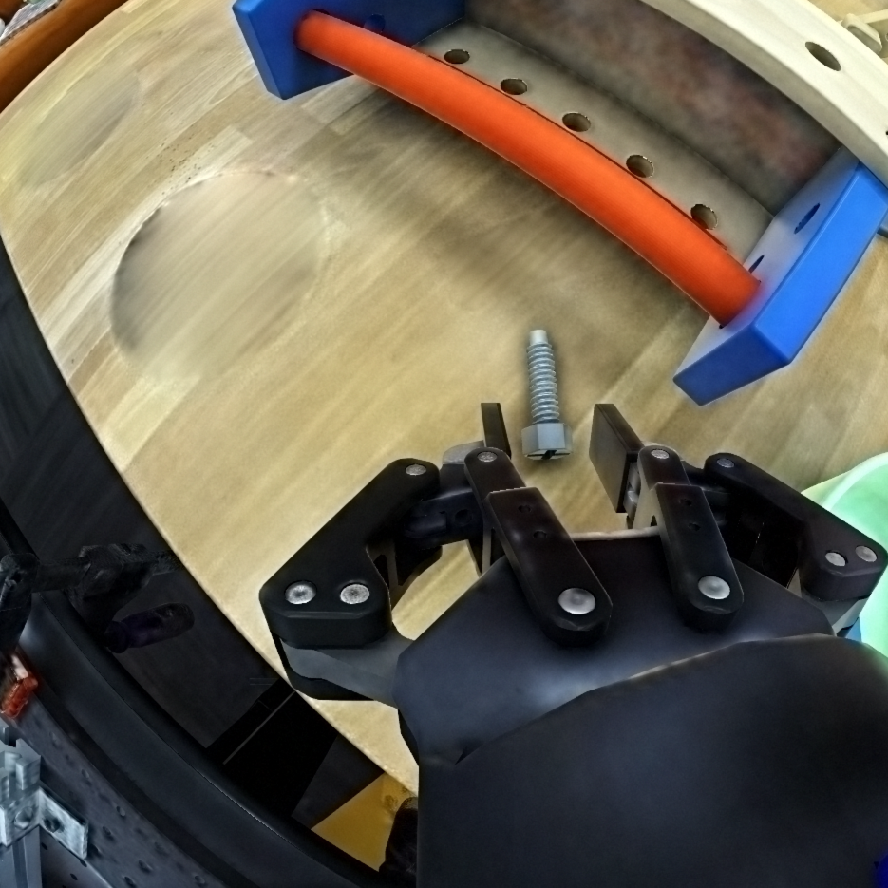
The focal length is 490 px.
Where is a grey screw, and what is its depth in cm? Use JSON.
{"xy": [545, 445], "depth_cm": 17.7}
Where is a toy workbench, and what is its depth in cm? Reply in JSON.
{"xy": [708, 71], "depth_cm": 16.3}
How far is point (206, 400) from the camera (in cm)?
19.8
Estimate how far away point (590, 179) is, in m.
0.141
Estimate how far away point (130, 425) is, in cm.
19.6
